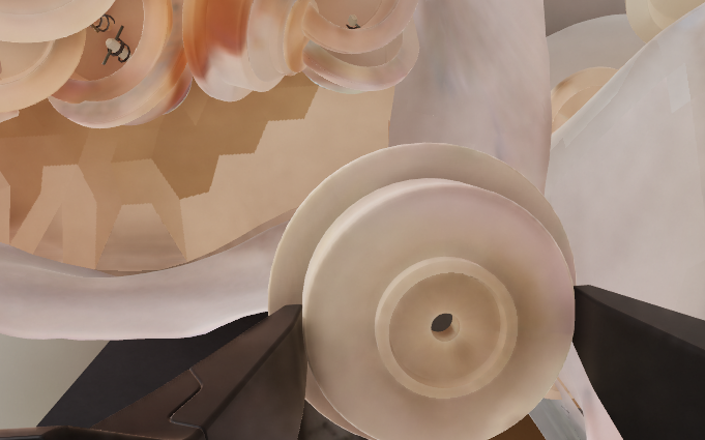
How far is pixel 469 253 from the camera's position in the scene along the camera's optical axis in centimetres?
9.8

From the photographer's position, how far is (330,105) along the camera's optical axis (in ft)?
1.020

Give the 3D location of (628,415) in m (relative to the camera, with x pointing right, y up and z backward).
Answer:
(0.047, -0.033, -0.085)

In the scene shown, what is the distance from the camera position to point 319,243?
0.359 ft

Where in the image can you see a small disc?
(339, 262)

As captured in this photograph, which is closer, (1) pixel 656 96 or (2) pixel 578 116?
(1) pixel 656 96

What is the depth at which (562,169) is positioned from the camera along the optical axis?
0.948 feet

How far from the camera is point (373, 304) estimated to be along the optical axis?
0.323 feet

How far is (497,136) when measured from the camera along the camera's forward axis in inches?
9.00

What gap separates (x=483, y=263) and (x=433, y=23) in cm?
19.0

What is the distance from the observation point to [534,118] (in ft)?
0.679

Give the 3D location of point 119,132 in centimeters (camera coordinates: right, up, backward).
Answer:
(-14.1, 5.3, -30.8)

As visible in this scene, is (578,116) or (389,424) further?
(578,116)

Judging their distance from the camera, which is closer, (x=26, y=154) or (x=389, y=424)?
(x=389, y=424)

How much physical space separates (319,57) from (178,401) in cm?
21.1

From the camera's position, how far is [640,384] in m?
0.081

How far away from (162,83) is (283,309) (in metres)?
0.158
